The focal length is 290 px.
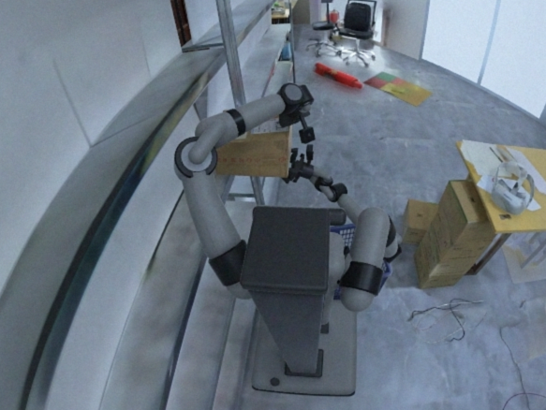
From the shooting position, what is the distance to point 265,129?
89.7 cm

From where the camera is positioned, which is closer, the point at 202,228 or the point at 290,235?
the point at 290,235

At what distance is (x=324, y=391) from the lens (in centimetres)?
107.0

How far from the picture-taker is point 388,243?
2.261 feet

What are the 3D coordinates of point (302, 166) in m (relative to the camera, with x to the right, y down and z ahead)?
(0.103, -0.138, 1.017)

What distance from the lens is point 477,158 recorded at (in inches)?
43.63

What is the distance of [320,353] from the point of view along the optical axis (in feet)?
3.62

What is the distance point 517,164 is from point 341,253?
1.05 metres

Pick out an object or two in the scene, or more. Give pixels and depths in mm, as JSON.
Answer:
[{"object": "white paper sheets", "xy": [469, 150], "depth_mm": 1149}]

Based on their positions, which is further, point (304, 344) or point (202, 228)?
point (304, 344)

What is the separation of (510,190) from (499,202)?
0.07 m

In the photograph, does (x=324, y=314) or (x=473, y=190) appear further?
(x=473, y=190)

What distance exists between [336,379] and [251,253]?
104.9 centimetres

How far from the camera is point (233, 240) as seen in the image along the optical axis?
1.802 feet

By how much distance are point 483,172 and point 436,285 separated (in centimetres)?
72.8

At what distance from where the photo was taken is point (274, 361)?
1177 millimetres

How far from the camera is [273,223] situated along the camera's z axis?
400 mm

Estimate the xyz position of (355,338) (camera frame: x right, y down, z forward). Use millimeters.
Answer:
(373, 628, 1211)
